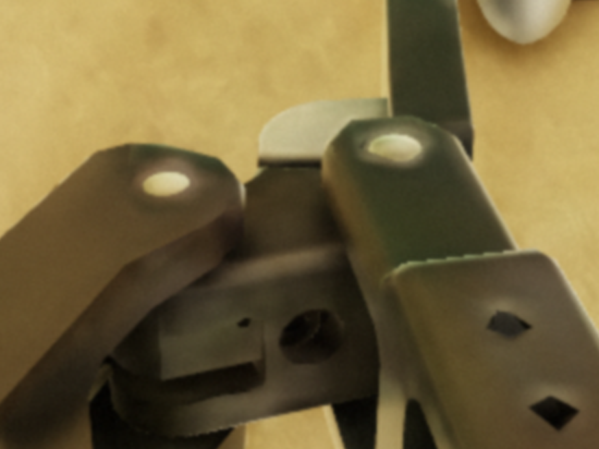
Estimate depth: point (478, 369). A rough figure will do.

~9 cm

Kindly provide the distance between point (454, 243) and point (275, 345). A rough figure will do.

~2 cm

From where this photo was taken, how far away is point (454, 243)? A rough figure will do.

~11 cm

